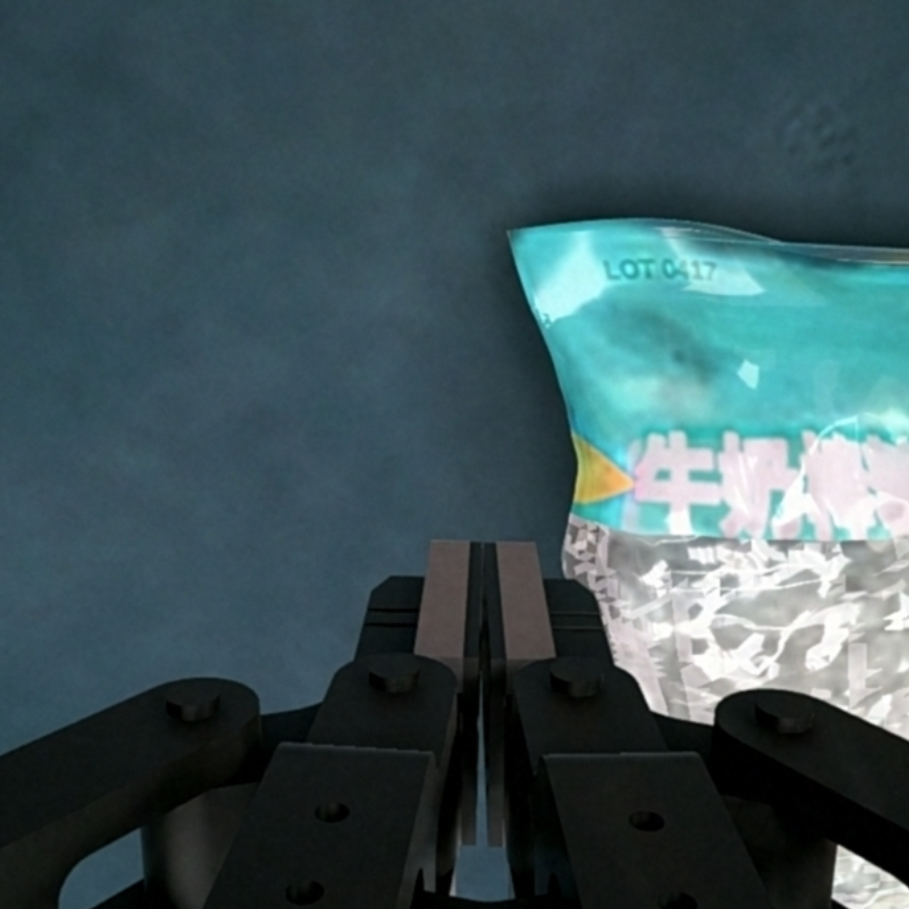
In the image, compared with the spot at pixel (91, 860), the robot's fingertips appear higher.
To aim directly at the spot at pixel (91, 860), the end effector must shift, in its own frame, down.
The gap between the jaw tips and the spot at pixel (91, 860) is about 22 centimetres.
